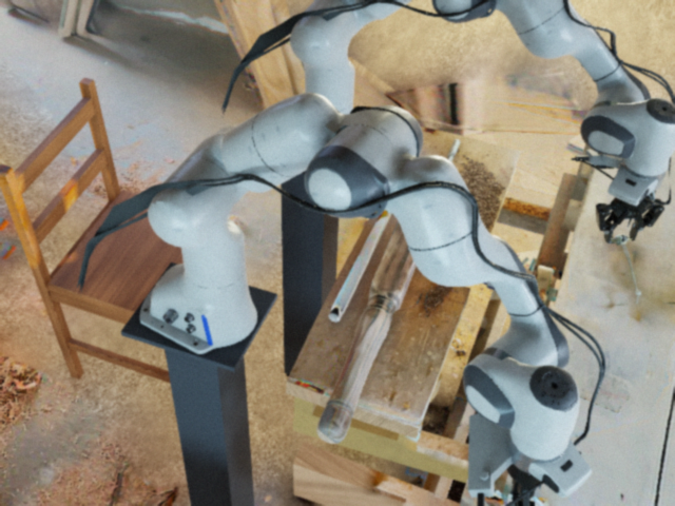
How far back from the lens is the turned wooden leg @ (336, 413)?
162 centimeters

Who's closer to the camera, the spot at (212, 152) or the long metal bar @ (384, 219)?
the spot at (212, 152)

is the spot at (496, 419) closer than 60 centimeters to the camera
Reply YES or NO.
NO

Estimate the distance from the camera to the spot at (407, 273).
187 centimeters

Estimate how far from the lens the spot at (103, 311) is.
233 centimeters

